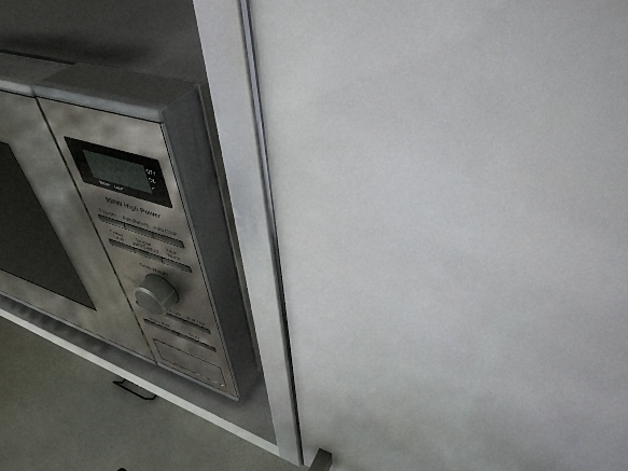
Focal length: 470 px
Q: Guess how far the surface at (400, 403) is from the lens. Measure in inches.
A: approx. 10.3 inches
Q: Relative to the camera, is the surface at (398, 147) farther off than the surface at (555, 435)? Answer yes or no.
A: no
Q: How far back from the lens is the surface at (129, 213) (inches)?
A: approx. 11.2 inches
